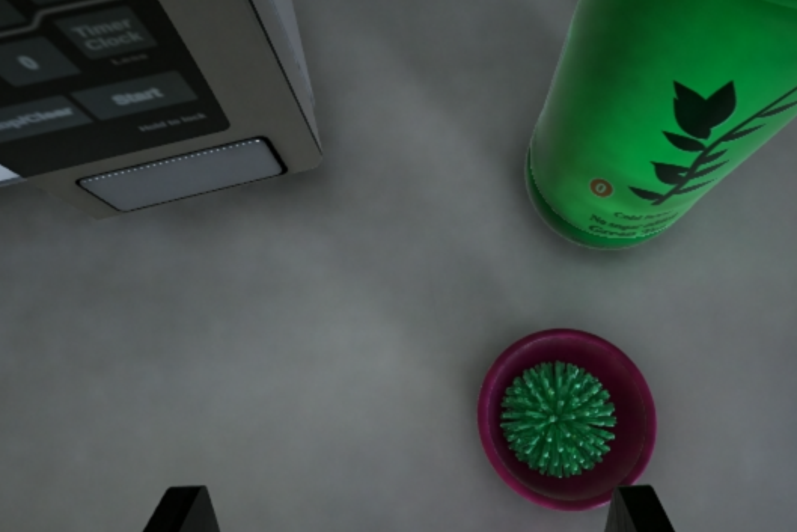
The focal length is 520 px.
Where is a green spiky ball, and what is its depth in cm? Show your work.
Pixel: (541, 397)
Edge pixels: (506, 412), (613, 425)
Size in the image = sqrt((613 - 506)^2 + (425 - 412)^2) = 108 px
True size: about 3.9 cm
Depth = focal length * true size / size in the image = 520 * 3.9 / 108 = 18.8 cm
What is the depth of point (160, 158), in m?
0.170
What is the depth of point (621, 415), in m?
0.192
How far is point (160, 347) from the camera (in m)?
0.218
